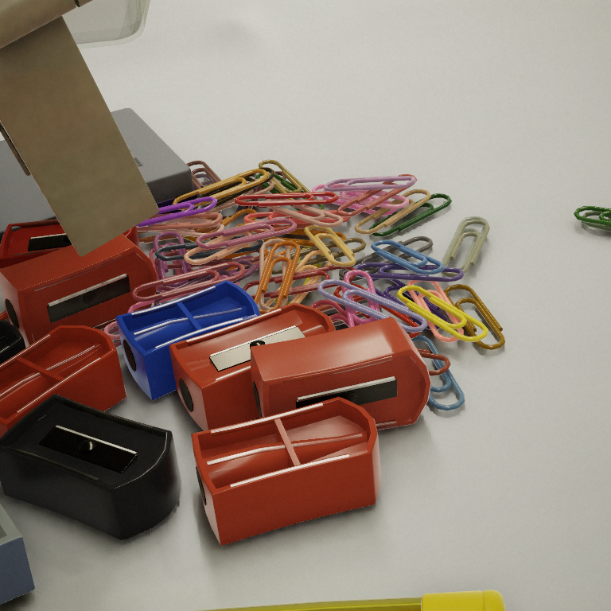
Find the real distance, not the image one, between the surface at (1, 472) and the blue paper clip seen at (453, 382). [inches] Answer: The distance from the surface at (1, 472) to the blue paper clip seen at (453, 382) is 3.9 inches.
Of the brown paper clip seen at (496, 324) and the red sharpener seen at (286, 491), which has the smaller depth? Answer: Looking at the brown paper clip seen at (496, 324) and the red sharpener seen at (286, 491), what sits nearer the lens is the red sharpener.
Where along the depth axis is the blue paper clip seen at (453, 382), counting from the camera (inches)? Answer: From the look of it, the blue paper clip seen at (453, 382) is 10.3 inches from the camera.
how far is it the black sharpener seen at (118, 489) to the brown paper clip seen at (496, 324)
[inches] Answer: From the black sharpener seen at (118, 489) to the brown paper clip seen at (496, 324) it is 4.0 inches.
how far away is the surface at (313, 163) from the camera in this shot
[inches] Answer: In camera coordinates, the surface at (313, 163) has a depth of 14.4 inches.
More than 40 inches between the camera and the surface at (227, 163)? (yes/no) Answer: no
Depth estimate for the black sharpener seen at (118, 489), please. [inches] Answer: The camera depth at the black sharpener seen at (118, 489) is 8.8 inches.
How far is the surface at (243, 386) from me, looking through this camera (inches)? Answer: The picture puts the surface at (243, 386) at a depth of 9.9 inches.
